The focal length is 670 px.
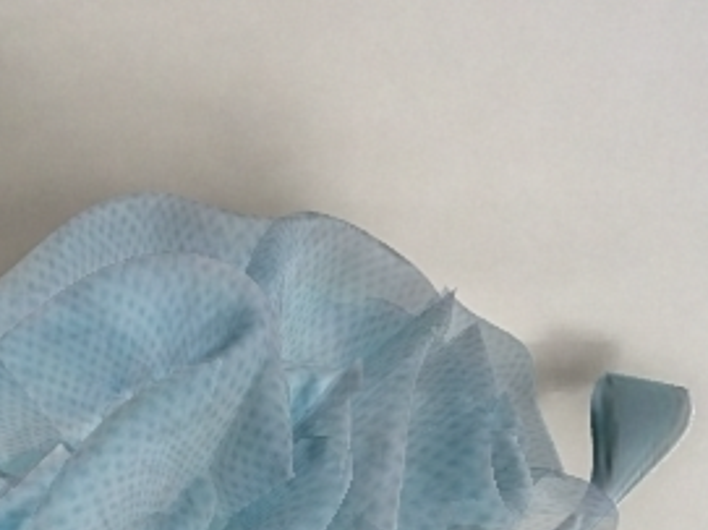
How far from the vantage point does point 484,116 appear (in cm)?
15.7

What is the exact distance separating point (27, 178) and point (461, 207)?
9.3 centimetres

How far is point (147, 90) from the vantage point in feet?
0.453

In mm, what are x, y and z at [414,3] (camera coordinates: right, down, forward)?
(8, -48, 149)

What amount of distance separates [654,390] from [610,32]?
0.073m

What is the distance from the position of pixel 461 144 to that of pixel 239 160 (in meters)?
0.046

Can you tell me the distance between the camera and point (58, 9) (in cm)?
13.1

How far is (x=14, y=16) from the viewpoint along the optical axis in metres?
0.128

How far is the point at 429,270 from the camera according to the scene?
0.532 feet

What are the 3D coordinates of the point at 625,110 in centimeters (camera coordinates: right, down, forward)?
(5.0, -2.9, 16.5)

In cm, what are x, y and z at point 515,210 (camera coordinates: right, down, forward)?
(3.1, -1.0, 16.4)

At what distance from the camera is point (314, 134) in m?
0.149

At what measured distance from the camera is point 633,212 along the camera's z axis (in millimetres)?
171

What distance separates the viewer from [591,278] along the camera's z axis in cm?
17.2

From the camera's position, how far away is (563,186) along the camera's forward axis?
165 millimetres
